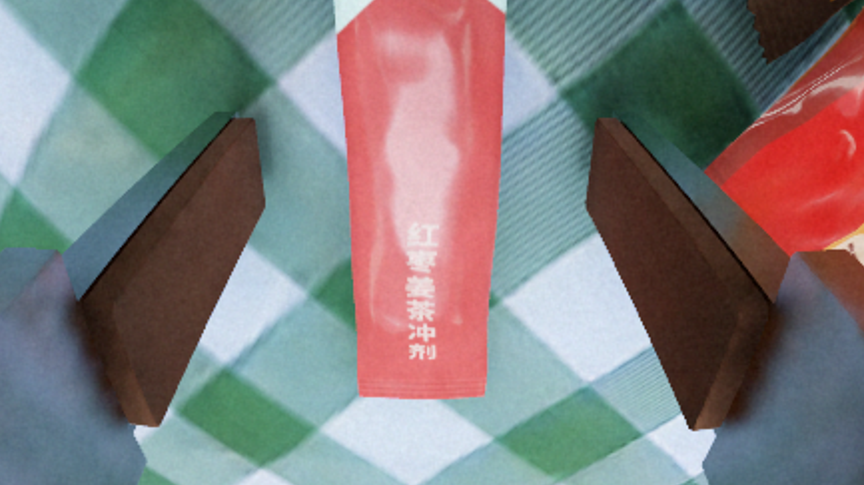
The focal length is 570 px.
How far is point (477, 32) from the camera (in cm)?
7.7
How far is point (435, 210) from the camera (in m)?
0.089
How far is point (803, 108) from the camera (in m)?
0.063
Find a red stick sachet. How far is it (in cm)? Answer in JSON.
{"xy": [439, 22], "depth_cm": 7.6}
